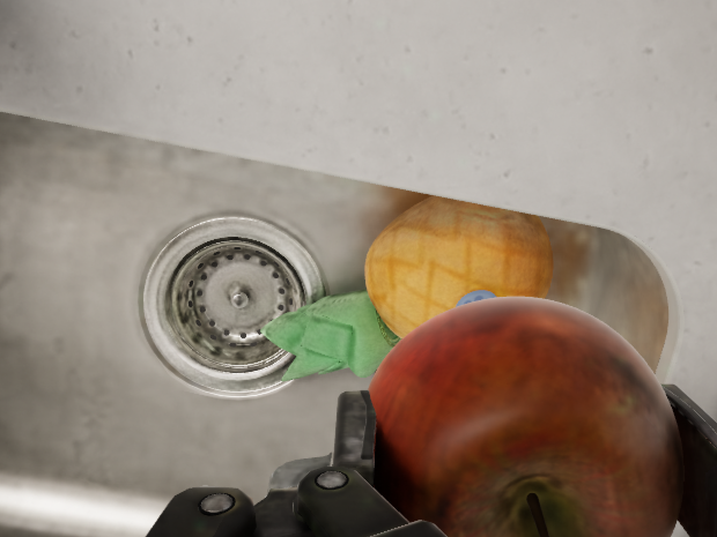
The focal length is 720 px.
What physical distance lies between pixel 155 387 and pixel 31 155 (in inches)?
6.14

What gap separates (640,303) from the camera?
0.34 meters

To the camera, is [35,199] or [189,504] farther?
[35,199]

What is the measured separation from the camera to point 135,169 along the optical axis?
1.372 ft

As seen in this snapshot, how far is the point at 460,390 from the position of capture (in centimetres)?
13.3

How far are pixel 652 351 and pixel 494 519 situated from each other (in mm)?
204

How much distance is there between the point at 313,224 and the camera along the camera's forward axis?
0.43 m

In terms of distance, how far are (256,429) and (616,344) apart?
0.35 meters

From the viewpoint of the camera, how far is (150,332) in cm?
44.5

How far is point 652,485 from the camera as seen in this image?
5.17 inches

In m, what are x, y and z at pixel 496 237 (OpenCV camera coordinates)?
(0.067, -0.015, 0.350)

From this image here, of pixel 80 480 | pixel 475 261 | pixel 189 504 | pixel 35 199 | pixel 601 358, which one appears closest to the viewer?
pixel 189 504

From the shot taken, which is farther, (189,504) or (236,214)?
(236,214)

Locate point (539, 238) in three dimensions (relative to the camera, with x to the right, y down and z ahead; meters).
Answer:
(0.090, -0.015, 0.361)

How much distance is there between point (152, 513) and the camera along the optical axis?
46.7cm

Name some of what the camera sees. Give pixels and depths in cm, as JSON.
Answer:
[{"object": "sink drain strainer", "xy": [250, 274], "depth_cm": 46.5}]

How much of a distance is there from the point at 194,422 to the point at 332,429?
0.09m

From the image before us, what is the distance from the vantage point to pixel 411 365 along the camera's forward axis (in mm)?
147
